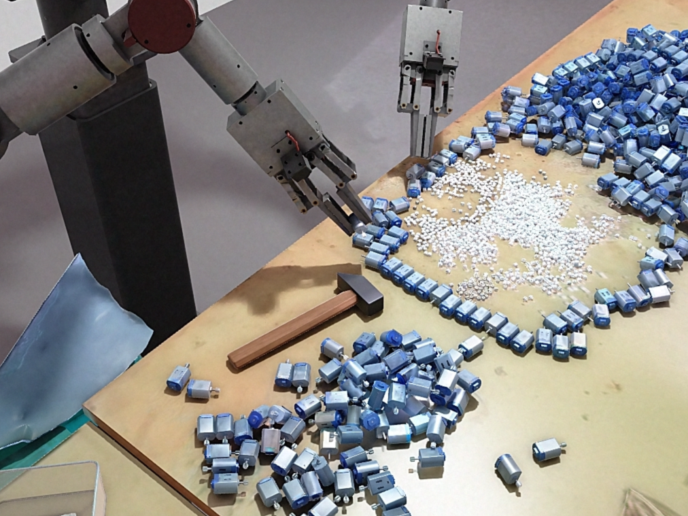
The motors at (653, 292) are at a depth of 1.02 m.
As far as I can tell, the point at (647, 120) is 1.26 m from the camera.
When the point at (247, 266) and the point at (122, 466) are compared by camera distance, the farther is the point at (247, 266).
